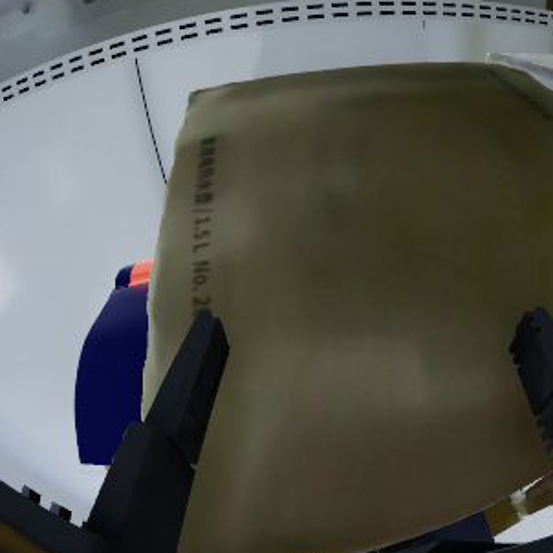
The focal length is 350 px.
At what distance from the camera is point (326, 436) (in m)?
0.086

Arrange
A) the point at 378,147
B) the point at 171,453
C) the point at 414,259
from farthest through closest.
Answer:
the point at 378,147
the point at 414,259
the point at 171,453

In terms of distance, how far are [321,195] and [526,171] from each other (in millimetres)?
99

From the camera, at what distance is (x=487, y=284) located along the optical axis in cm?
10.2

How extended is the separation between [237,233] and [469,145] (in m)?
0.119

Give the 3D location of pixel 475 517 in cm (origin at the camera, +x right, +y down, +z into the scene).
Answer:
(13.3, 19.3, 19.6)

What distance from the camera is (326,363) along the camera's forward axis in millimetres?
98

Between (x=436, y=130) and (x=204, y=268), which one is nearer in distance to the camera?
(x=204, y=268)

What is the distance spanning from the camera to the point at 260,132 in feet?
0.563

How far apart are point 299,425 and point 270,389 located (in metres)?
0.013

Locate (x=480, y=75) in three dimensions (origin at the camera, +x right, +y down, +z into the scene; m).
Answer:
(0.142, -0.141, 0.191)

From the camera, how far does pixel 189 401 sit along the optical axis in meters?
0.076

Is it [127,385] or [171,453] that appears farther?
[127,385]

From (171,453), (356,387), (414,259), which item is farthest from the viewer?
(414,259)

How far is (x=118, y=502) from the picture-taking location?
0.168 feet

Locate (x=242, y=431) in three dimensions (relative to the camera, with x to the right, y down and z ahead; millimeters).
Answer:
(-11, 42, 91)

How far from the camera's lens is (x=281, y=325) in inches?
4.25

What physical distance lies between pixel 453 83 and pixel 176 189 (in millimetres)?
186

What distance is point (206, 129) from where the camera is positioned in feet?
0.595

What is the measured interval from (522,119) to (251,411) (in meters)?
0.204

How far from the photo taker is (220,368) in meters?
0.096

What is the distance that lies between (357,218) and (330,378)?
61 mm

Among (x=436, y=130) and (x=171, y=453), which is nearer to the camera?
(x=171, y=453)
